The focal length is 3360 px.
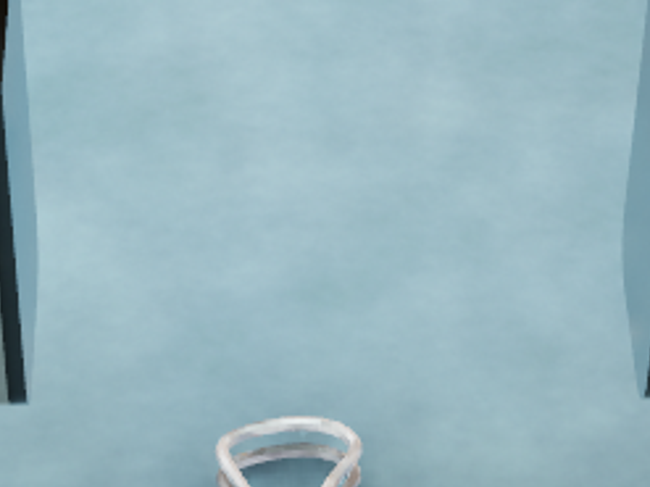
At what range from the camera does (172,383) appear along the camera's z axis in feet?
1.230

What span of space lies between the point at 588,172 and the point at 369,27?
0.124 feet

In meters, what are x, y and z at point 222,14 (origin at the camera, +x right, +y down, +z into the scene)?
(-0.013, -0.029, 0.424)

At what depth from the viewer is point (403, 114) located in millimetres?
410

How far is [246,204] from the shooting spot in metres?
0.397

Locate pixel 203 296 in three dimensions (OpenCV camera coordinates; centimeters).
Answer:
(-1.4, 0.6, 38.6)

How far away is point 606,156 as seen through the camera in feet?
1.328

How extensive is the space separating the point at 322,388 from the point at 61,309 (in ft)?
0.106

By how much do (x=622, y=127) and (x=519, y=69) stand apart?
0.016 m

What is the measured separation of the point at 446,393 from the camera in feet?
1.228

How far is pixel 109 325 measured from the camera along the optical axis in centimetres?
38.2

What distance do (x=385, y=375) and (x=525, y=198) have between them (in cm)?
3.5

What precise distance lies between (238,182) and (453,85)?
0.032 m

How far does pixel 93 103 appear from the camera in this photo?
411 millimetres

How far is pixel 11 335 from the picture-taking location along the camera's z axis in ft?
0.922

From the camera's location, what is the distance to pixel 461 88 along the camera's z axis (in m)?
0.414

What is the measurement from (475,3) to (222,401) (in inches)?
3.07

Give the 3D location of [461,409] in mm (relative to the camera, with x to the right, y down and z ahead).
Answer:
(15, 18, 372)
